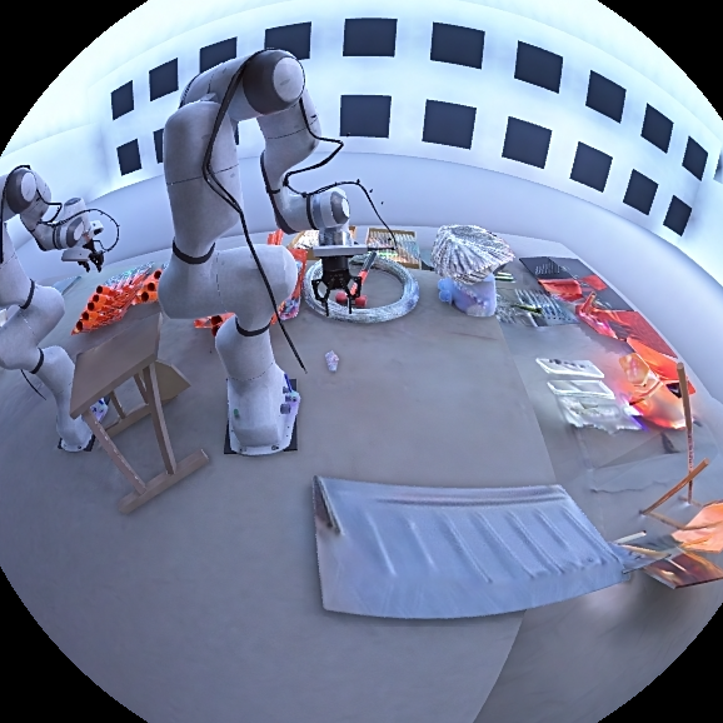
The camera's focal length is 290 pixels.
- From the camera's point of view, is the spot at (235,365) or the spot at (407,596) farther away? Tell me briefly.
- It would be the spot at (235,365).
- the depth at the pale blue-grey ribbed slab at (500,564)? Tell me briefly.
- That's 39.9 cm.
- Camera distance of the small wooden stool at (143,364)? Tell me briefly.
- It's roughly 44.6 cm from the lens.
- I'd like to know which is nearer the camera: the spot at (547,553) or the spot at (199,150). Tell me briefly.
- The nearer one is the spot at (199,150).
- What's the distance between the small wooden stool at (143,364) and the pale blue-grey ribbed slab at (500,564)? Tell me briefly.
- I get 75.6 cm.
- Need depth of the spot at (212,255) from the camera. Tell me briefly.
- That's 40.7 cm.
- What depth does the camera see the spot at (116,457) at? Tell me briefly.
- Close to 42.3 cm.
